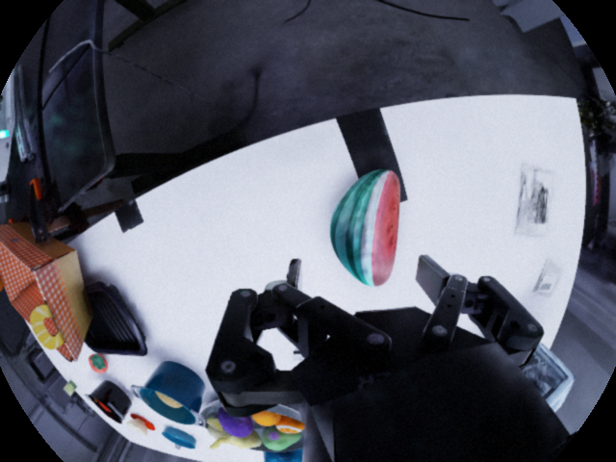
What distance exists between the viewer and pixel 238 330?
0.082 m

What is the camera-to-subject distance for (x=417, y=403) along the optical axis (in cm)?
3.2

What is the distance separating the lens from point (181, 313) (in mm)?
297

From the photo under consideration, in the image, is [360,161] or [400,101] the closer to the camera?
[360,161]

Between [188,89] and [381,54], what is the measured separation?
92.7 cm

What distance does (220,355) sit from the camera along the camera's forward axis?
0.225 feet

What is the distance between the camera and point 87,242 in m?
0.266

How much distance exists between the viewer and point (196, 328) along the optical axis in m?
0.305

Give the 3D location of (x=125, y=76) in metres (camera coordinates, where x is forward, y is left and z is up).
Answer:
(0.801, 1.020, 0.864)

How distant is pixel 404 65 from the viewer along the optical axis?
83.6cm

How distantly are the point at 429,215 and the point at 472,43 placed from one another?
4.547ft

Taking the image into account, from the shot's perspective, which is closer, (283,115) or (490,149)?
(490,149)

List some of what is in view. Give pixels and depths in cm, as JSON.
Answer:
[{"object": "watermelon slice", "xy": [360, 209], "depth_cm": 20.4}, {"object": "blue pot", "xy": [170, 377], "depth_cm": 28.8}, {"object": "black pot", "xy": [115, 398], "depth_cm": 33.2}, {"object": "orange checkered basket", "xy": [57, 297], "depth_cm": 17.9}, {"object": "black baking tray", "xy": [117, 328], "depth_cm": 31.2}, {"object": "clear packet", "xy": [534, 219], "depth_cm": 25.7}]

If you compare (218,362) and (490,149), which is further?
(490,149)

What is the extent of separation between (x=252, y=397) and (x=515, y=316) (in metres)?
0.116

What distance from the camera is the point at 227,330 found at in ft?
0.269

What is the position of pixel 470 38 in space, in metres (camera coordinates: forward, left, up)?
(0.751, -0.916, 1.085)

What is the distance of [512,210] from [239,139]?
0.916m
